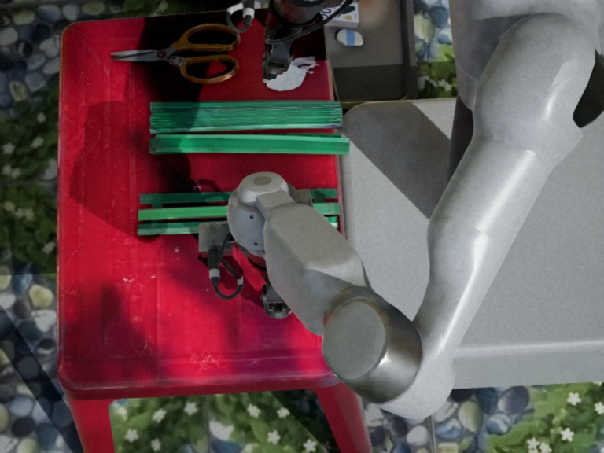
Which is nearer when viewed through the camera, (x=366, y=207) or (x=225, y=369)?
(x=225, y=369)

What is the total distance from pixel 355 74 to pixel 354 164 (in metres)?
0.418

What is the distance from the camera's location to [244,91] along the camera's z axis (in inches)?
84.52

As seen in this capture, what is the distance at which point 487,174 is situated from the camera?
138.5 centimetres

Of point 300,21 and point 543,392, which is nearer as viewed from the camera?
point 300,21

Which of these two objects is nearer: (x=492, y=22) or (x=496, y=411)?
(x=492, y=22)

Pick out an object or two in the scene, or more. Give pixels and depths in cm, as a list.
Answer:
- scissors [136, 55]: 217.0 cm
- light green strip [149, 211]: 206.5 cm
- small blue white block [352, 38]: 273.3 cm
- long green strip [258, 145]: 210.5 cm

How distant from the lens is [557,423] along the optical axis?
2433 mm

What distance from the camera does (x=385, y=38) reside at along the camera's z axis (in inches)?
107.95

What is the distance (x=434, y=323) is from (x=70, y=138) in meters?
0.920

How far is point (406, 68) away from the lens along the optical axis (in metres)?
2.702

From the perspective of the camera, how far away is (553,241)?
2.276 metres

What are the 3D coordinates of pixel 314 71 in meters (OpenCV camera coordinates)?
(0.021, -0.245, 2.156)

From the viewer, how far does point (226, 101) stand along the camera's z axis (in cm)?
213.6

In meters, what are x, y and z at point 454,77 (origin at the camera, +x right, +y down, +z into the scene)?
(0.304, -0.296, 2.706)

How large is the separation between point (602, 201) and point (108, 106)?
2.760ft

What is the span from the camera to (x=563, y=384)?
2.460 metres

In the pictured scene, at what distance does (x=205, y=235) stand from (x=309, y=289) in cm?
29.1
